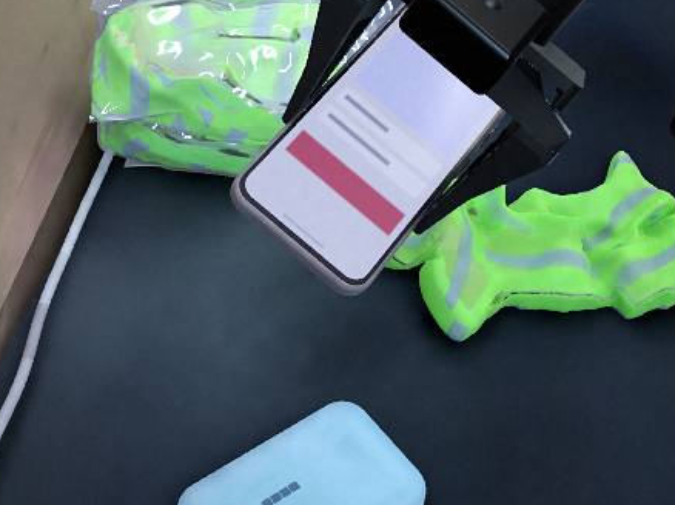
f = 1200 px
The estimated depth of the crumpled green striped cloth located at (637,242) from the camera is twenty-seven inches.
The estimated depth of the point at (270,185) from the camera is twenty-one inches.
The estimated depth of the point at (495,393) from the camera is twenty-six inches.
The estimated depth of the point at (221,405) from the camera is twenty-five inches.
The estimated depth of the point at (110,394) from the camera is twenty-five inches.
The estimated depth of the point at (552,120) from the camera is twenty inches.
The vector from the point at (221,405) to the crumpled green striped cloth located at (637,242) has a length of ten inches.
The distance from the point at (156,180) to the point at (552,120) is twelve inches.
